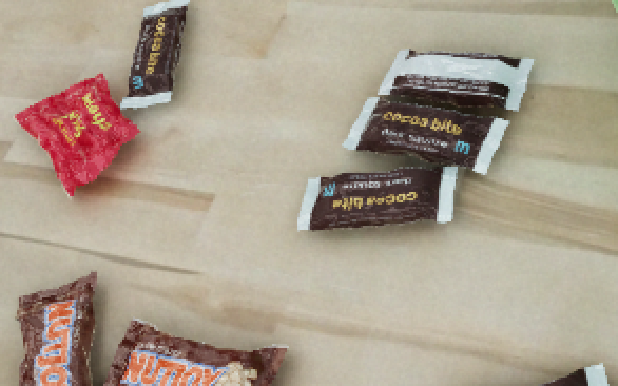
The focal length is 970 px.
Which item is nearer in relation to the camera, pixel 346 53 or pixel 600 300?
pixel 600 300

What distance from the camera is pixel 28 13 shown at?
0.669 metres

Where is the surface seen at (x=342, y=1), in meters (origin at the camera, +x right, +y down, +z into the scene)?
(0.020, -0.112, 0.566)

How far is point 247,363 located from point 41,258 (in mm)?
163

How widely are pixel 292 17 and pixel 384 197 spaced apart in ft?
0.521

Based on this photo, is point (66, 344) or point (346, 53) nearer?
point (66, 344)

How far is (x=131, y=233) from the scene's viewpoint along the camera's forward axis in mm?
527

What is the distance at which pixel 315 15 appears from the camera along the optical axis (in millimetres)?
568

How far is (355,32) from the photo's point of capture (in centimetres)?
54.8

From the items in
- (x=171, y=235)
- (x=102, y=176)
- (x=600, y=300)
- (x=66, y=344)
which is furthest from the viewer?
(x=102, y=176)

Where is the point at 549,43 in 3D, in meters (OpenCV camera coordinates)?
(0.124, -0.077, 0.493)

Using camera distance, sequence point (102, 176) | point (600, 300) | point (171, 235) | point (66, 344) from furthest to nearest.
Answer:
point (102, 176)
point (171, 235)
point (66, 344)
point (600, 300)

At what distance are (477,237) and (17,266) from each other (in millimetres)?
256

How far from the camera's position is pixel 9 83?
0.635 meters

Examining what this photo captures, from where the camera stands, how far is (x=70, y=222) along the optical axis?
54.8 centimetres

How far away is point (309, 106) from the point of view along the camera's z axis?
531mm

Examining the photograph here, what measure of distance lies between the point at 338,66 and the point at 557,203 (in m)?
0.157

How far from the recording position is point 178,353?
450mm

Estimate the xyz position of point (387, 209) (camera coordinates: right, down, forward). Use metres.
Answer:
(0.037, 0.008, 0.458)

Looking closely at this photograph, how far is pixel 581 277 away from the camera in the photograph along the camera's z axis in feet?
1.369

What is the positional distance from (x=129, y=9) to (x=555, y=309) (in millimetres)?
353
